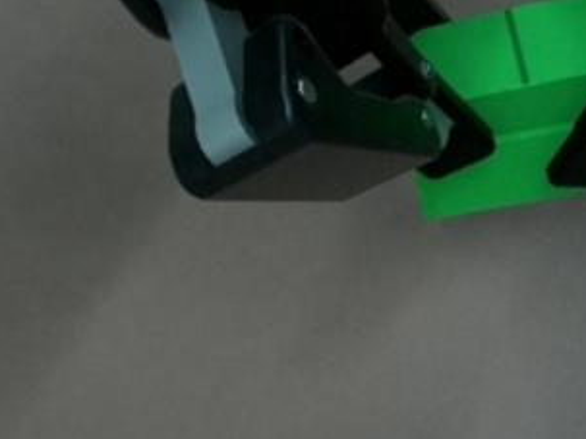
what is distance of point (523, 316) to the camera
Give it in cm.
Somewhere near 31.1 cm.

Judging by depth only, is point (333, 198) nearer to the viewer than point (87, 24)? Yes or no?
yes

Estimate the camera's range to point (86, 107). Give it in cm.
It's 44.4 cm away.

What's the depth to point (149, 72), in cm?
About 44.5 cm from the camera.

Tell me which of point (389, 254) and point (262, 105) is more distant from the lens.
Point (389, 254) is farther.

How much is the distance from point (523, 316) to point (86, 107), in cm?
About 28.4 cm.

